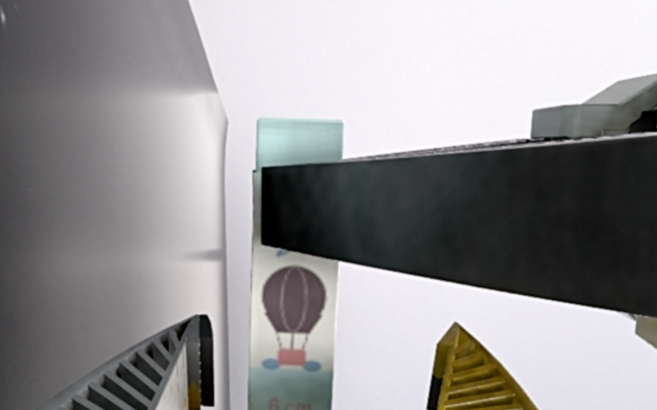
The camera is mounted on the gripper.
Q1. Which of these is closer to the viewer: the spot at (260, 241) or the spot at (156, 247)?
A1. The spot at (260, 241).

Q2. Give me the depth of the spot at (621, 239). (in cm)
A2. 7.9 cm.

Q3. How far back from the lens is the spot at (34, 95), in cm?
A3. 21.1 cm.

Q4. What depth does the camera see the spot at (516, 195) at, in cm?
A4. 8.2 cm.

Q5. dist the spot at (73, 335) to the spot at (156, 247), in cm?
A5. 13.9 cm.

